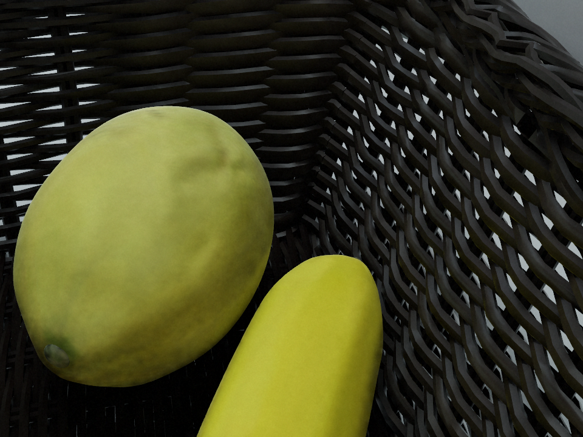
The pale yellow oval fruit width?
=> 7.3 centimeters
